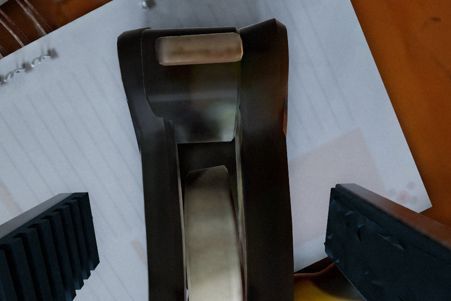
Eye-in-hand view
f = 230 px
You're looking through the wrist camera. How would you move to aim straight at the black tape dispenser at [201, 152]?
left: 0.3 centimetres / up: 1.7 centimetres
In the tool frame, what's the up-or-down component of the offset to the spot at [333, 76] from the tool axis?
up: 5.0 centimetres
Report the horizontal and vertical correction that brings the gripper in line with the spot at [26, 40].
left: 9.0 centimetres / up: 6.8 centimetres
